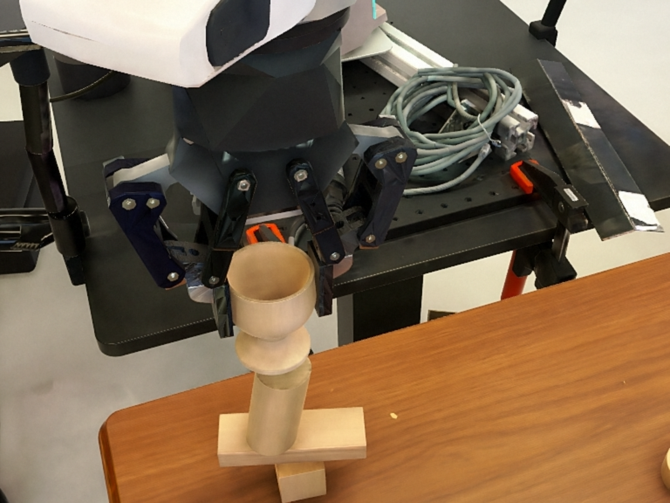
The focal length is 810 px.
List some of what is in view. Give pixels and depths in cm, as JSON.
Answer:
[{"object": "long wooden plank block", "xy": [345, 438], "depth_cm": 48.8}, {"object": "wooden cup", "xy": [269, 326], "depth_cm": 39.9}, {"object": "long dark angled strip", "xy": [609, 176], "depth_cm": 78.2}]

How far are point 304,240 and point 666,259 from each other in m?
0.308

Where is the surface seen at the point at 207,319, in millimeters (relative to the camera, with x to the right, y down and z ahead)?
(-106, 56, 670)

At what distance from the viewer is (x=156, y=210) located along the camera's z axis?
344 mm

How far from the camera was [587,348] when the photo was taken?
0.597m

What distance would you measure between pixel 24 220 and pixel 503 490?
474 millimetres

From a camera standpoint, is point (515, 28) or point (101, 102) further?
point (515, 28)

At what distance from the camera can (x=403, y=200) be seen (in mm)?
762

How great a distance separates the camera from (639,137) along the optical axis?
2.799ft

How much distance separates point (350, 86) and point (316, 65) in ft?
2.055

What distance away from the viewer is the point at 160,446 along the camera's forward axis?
538 millimetres

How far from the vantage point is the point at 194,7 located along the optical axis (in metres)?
0.231

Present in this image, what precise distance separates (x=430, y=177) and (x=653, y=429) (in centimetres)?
33.3

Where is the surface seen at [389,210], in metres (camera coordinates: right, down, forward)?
(0.026, -0.019, 0.385)

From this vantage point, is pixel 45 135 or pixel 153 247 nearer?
pixel 153 247

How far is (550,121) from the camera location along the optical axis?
2.809ft

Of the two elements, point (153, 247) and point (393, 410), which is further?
point (393, 410)

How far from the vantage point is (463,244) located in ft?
2.403
